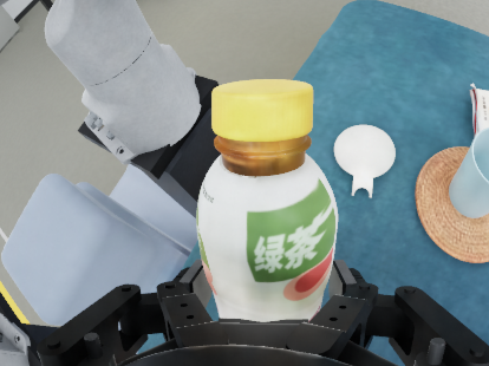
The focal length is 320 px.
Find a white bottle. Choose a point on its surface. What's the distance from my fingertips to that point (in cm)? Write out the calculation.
Where the fingertips would meet: pixel (269, 277), depth ≈ 17.2 cm
White bottle: pixel (246, 235), depth ≈ 12.0 cm
Ahead = object depth − fingertip depth = 12.0 − 17.2 = -5.2 cm
Right of the fingertips ≈ -0.7 cm
Down from the fingertips ≈ -2.8 cm
Distance = √(ahead² + right² + down²) = √((-5.2)² + (-0.7)² + (-2.8)²) = 5.9 cm
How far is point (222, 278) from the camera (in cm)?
13.6
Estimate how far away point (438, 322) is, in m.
0.094
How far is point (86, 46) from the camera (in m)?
0.261
